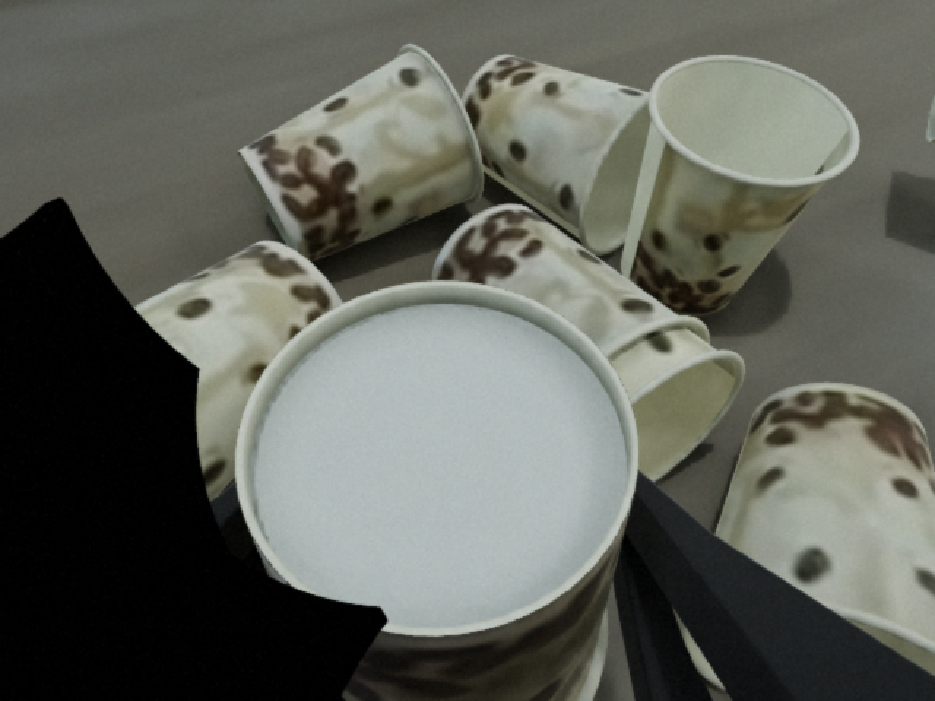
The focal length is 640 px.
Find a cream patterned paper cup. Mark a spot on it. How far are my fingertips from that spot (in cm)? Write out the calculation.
Where the fingertips would meet: pixel (447, 482), depth ~ 12.8 cm
Cream patterned paper cup: pixel (421, 136), depth ~ 27.1 cm
Ahead = object depth - fingertip depth = 27.1 - 12.8 = 14.3 cm
Right of the fingertips ~ -1.6 cm
Down from the fingertips ~ -11.8 cm
Distance = sqrt(ahead**2 + right**2 + down**2) = sqrt(14.3**2 + (-1.6)**2 + (-11.8)**2) = 18.6 cm
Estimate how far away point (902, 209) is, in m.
0.35
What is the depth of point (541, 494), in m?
0.09
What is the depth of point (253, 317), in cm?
21.5
